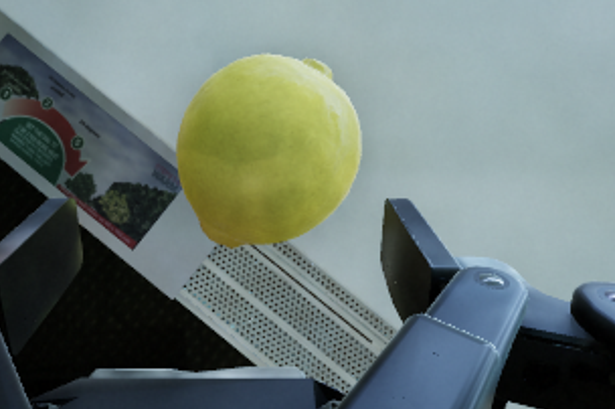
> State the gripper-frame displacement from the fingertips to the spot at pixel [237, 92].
The spot at pixel [237, 92] is 0.1 centimetres right, 3.4 centimetres up and 1.6 centimetres forward.
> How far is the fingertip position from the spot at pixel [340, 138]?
Around 4.2 centimetres to the spot at pixel [340, 138].
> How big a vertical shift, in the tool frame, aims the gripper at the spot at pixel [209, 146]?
Go 1.7 centimetres up.
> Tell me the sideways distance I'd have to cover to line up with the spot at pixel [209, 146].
About 0.8 centimetres left, I think.
